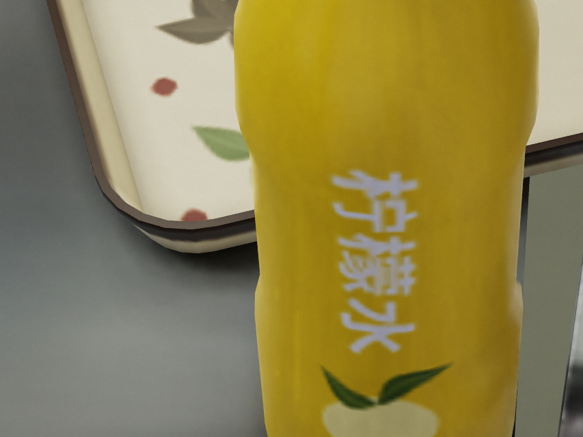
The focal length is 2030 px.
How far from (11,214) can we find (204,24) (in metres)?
0.082

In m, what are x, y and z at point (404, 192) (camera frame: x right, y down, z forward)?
(0.021, -0.005, 0.379)

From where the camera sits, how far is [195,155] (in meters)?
0.549

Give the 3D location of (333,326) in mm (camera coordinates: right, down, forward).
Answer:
(9, 22, 419)

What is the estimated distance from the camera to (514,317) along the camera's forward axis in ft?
1.455

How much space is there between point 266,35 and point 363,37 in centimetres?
2.1

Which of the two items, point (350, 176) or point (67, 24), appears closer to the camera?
point (350, 176)

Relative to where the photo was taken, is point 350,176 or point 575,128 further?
point 575,128

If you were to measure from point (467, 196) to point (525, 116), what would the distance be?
19mm

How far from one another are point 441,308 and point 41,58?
0.674 feet

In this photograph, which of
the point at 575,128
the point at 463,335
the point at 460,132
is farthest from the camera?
the point at 575,128

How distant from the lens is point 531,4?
38.1 centimetres

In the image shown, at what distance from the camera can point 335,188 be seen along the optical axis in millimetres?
381

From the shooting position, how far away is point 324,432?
448mm

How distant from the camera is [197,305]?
0.521 m

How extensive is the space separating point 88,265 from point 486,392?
0.132m

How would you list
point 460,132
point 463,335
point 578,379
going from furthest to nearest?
point 578,379 > point 463,335 > point 460,132

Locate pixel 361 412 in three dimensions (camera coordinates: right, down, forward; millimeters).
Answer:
(15, 42, 437)

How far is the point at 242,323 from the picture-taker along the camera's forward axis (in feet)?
1.697

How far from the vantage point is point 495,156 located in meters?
0.383

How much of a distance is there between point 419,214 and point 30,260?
17.5 centimetres

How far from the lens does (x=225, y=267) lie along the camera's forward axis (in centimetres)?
52.9
